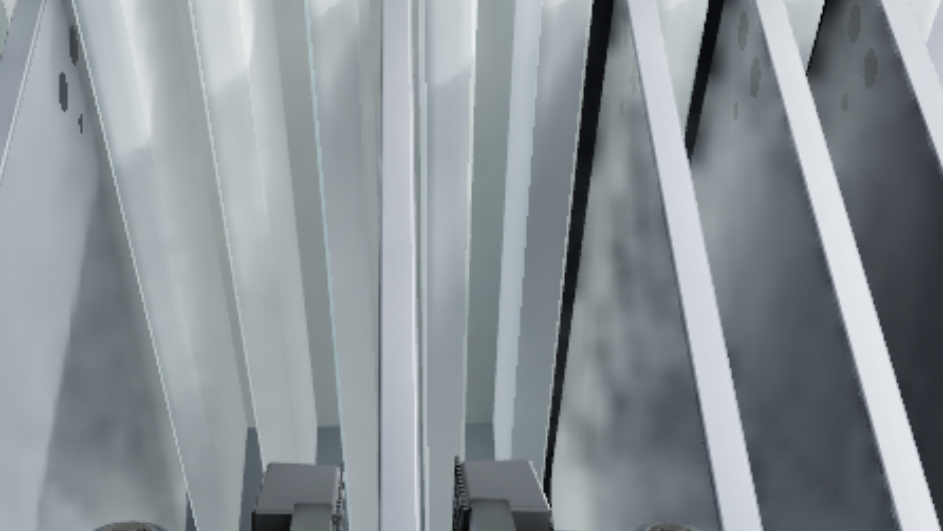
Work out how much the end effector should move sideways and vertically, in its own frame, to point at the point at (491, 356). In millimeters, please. 31 mm to the right, 47 mm down
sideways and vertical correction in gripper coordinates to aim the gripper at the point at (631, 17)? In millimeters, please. 43 mm to the right, 54 mm up
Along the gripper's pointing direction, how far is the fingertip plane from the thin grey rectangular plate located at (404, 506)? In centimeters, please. Around 2.1 cm
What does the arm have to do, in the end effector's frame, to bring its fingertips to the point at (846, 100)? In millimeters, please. 92 mm to the right, 38 mm up, 136 mm forward
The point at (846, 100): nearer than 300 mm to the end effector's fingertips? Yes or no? Yes
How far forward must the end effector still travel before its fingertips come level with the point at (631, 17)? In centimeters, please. Around 10.7 cm
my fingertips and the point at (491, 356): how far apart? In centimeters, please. Around 26.5 cm
